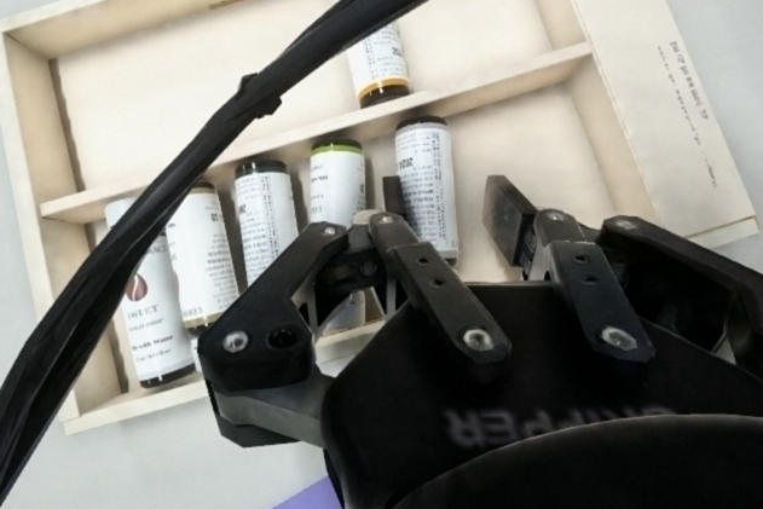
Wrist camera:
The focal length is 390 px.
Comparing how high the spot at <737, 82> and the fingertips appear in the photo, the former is higher.
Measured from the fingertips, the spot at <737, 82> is 15.3 centimeters away.
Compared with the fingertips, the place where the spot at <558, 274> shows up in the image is lower.
